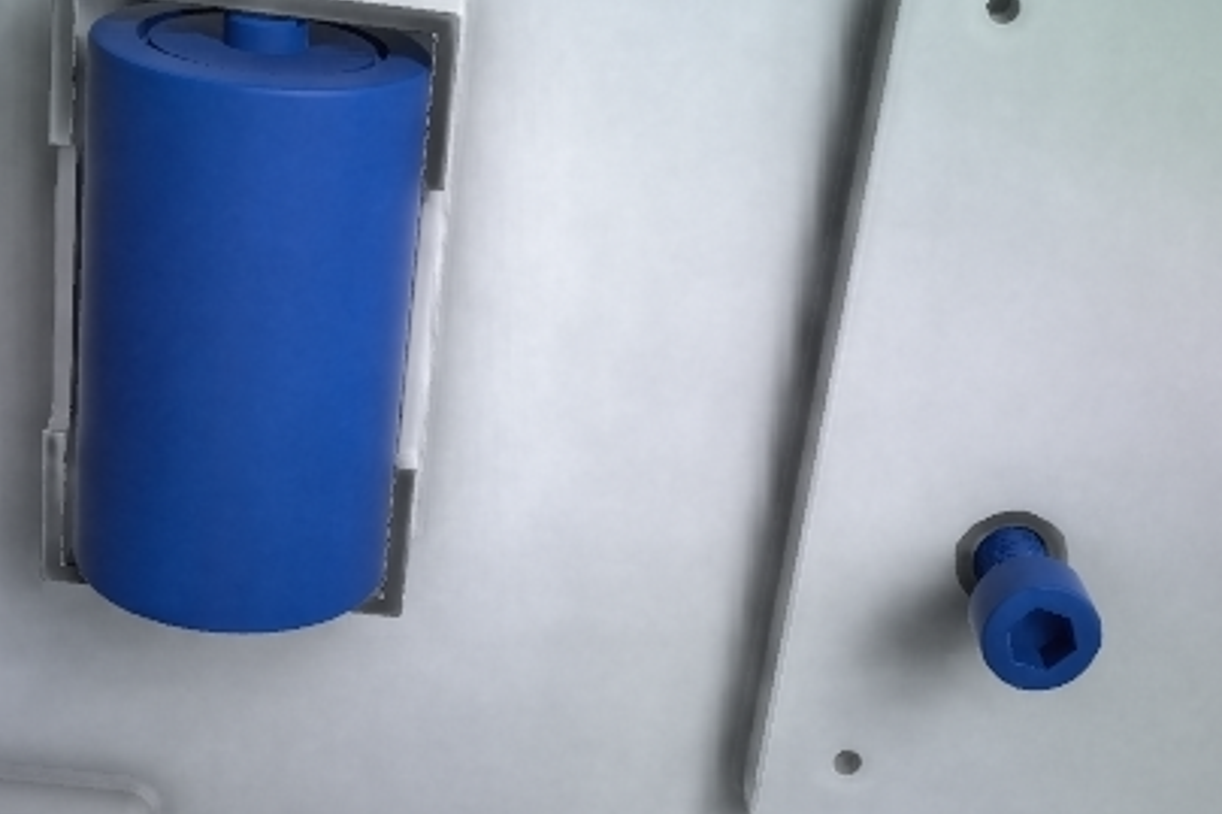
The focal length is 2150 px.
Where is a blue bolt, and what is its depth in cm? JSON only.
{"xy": [1020, 588], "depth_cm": 22.5}
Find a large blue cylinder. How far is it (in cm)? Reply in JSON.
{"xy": [195, 243], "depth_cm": 20.1}
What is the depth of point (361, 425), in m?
0.216
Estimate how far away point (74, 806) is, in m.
0.260
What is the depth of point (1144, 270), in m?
0.229
